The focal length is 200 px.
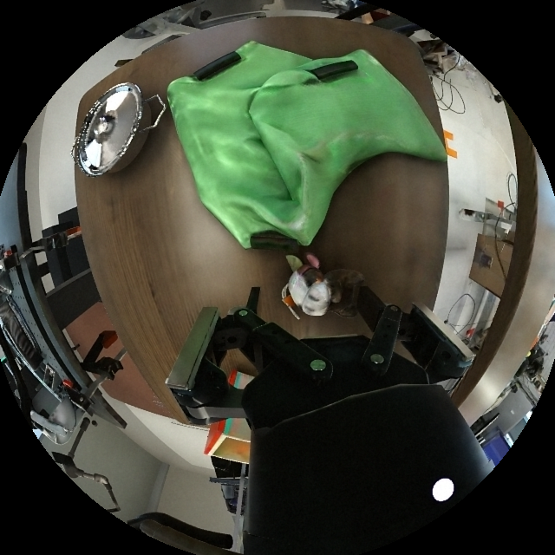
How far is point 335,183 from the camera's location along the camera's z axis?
14.1 centimetres

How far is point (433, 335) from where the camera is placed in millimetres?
86

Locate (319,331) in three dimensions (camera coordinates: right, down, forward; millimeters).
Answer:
(46, 59, 210)

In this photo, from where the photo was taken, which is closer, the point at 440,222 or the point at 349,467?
the point at 349,467

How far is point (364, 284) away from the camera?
0.615ft

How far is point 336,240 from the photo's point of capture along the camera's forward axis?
6.78 inches

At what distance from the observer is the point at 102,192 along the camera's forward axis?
0.151m

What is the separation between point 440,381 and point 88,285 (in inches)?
22.22

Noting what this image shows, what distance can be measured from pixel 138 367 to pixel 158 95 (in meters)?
0.367

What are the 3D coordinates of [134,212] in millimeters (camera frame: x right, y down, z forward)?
(-148, -68, 162)

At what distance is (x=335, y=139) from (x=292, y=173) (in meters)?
0.042

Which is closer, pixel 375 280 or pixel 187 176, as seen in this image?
pixel 187 176

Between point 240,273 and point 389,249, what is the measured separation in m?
0.148

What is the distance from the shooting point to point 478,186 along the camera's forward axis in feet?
2.244

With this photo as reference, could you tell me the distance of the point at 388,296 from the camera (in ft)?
0.631

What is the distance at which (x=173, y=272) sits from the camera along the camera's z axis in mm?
187

